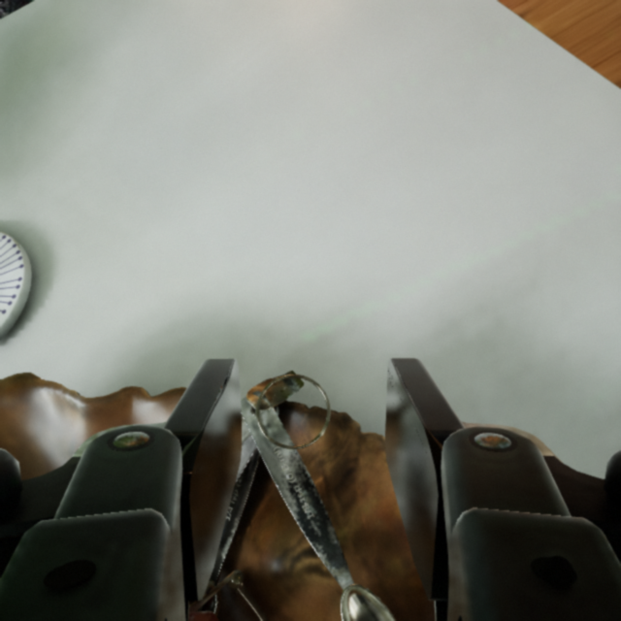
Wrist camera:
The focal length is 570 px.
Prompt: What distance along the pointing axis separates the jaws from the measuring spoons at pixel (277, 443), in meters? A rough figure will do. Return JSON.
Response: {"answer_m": 0.10}

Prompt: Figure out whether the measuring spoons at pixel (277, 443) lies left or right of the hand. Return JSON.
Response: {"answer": "left"}

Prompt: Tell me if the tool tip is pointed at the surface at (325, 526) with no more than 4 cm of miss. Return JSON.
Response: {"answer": false}

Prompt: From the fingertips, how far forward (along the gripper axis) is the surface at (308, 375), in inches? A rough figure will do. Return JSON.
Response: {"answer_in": 7}

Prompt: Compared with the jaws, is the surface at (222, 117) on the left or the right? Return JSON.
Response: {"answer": "left"}

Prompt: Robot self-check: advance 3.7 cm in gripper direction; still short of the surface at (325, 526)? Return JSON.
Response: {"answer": true}

